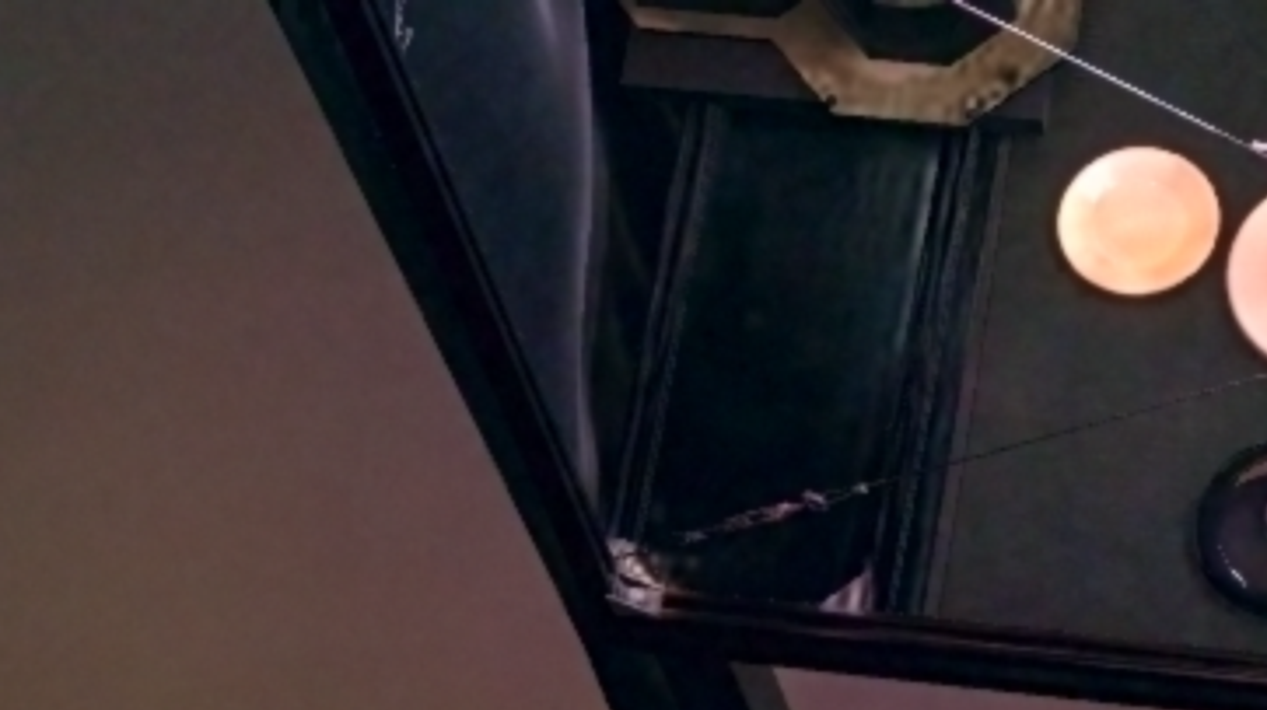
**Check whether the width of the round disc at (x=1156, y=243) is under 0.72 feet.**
Yep

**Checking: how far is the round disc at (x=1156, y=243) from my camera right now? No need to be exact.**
12 feet

